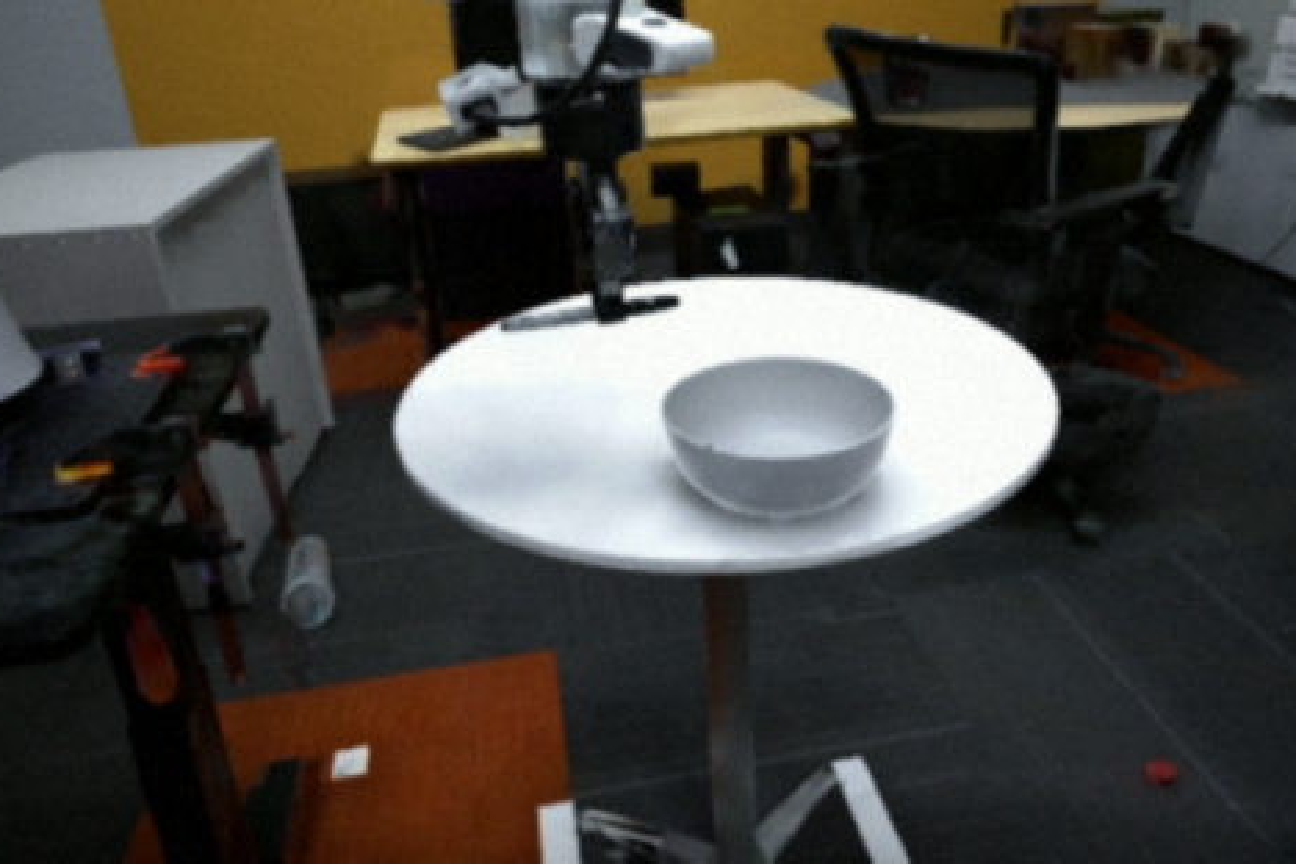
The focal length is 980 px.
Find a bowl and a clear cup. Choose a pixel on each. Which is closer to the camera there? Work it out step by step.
Bowl: at (815, 463), depth ≈ 64.4 cm
Clear cup: at (314, 605), depth ≈ 183.1 cm
Comparison: 64.4 < 183.1
Closer: bowl
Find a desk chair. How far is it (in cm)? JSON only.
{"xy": [923, 123], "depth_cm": 194.2}
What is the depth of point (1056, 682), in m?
1.569
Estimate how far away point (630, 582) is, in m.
1.857
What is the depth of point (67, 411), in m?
0.863
